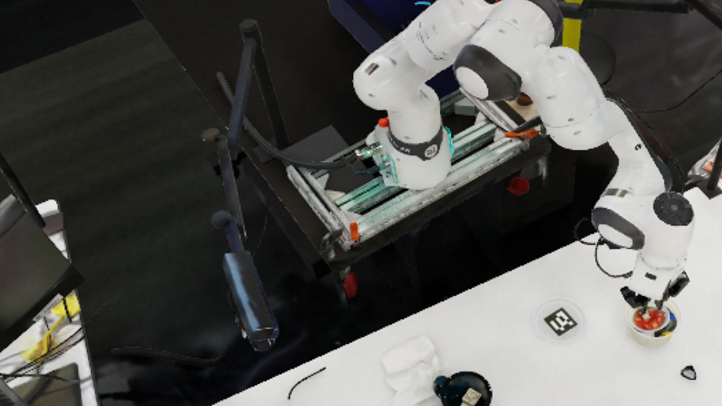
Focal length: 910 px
[request] Estimate, in the real 3D scene, the distance from the dark container at 443,387 to the crumpled white tissue at 414,379. Give it in feet.
[reply] Roughly 0.4 feet.
[request] What distance is the crumpled white tissue at 414,379 from the camera at? Give it in feet.
[reply] Roughly 6.4 feet.
[request] Which is the closer of the two, the spot at pixel 587,11 or the spot at pixel 124,308?
[reply] The spot at pixel 587,11.
[request] Along the camera's viewing axis, how much farther is the spot at pixel 293,26 than the spot at pixel 531,36? Give it in feet.
[reply] Roughly 3.3 feet.
[request] Tell me the distance between the camera and the dark container at 443,387. Give it in feet.
[reply] Roughly 6.1 feet.
